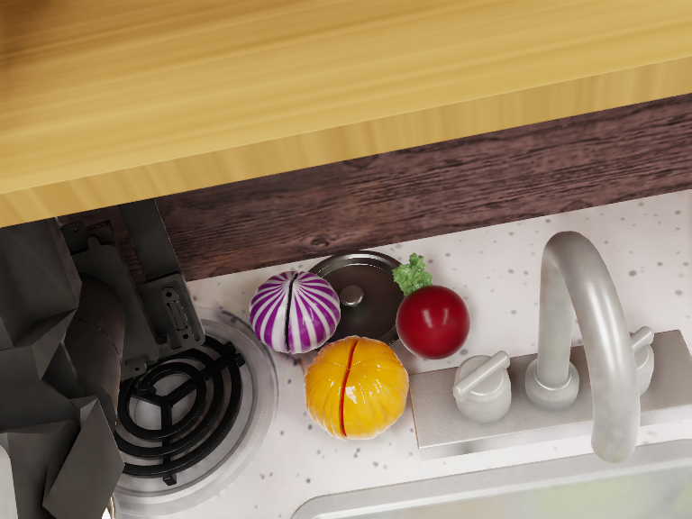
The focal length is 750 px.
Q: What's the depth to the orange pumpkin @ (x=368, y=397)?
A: 42.7 centimetres
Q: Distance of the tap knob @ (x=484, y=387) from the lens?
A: 41.7 centimetres
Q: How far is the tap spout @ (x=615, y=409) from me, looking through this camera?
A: 27.9 centimetres
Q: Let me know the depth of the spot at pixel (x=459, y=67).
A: 22.0 centimetres
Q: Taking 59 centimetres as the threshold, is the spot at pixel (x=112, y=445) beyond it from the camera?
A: no
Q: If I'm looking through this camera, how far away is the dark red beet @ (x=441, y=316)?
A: 45.8 centimetres
